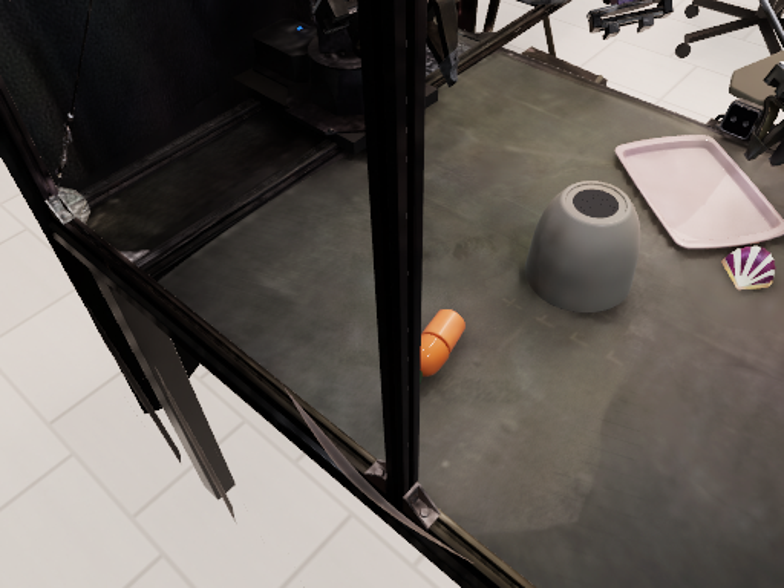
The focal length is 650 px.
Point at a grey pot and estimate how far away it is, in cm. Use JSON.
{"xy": [599, 221], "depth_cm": 67.8}
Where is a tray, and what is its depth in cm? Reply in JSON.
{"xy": [671, 178], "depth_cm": 89.1}
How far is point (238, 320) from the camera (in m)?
0.743
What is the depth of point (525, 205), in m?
0.863
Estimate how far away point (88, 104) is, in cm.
84.5
